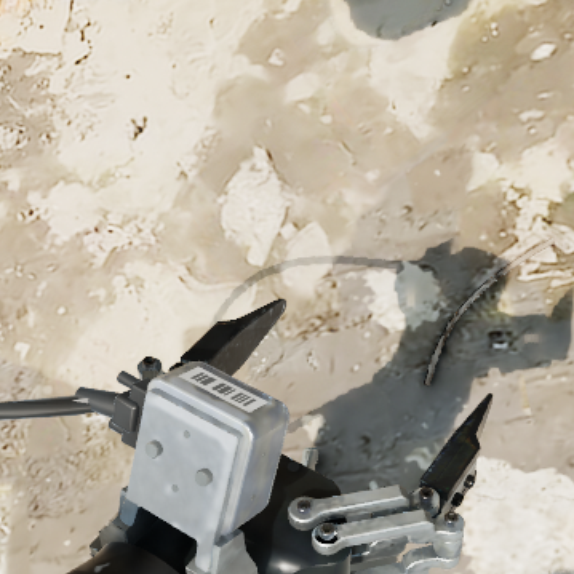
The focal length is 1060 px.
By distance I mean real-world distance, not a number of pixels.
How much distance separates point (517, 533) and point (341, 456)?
0.490ft

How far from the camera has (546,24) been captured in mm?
889

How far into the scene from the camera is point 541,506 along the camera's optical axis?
2.578 ft

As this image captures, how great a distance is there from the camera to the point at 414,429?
0.83 meters

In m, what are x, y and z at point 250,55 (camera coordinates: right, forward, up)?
(-0.033, 0.979, 0.212)

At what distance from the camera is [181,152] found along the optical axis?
97.5 cm

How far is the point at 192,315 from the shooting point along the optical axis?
3.037ft

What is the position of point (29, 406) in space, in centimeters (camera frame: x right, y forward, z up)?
(-8.5, 35.4, -4.0)

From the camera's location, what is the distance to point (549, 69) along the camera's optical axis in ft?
2.88

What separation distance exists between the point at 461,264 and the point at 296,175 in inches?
6.70

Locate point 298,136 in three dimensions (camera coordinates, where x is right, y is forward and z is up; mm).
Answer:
(10, 939, 132)

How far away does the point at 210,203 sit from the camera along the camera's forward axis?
95.0 cm

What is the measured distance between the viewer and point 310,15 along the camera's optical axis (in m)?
0.97

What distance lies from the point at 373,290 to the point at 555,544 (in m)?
0.25

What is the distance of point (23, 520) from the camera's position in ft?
3.04

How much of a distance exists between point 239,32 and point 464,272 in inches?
12.65

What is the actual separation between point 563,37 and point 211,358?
1.853 feet
